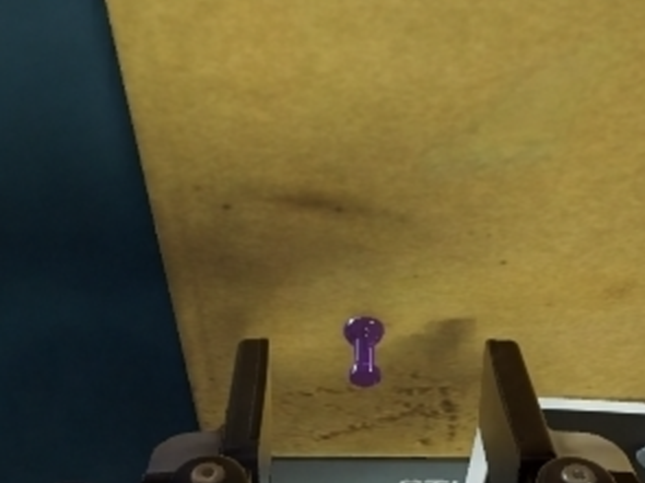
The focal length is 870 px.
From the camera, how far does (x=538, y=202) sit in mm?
162

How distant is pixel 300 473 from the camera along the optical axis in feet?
0.837

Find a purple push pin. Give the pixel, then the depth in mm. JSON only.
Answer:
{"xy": [359, 333], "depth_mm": 189}

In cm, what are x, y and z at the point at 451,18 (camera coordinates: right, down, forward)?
(1.9, -3.4, 13.0)

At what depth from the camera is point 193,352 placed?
20.4cm

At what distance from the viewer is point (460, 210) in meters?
0.164

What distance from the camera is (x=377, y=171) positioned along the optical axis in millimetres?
156

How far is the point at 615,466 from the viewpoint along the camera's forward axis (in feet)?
0.471

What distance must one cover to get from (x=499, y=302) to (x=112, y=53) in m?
0.095

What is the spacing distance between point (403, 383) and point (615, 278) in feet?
0.196

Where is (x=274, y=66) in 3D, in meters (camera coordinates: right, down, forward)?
(-0.008, -0.028, 0.138)

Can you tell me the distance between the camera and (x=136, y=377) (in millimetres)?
240

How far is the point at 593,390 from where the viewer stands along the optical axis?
0.709 ft
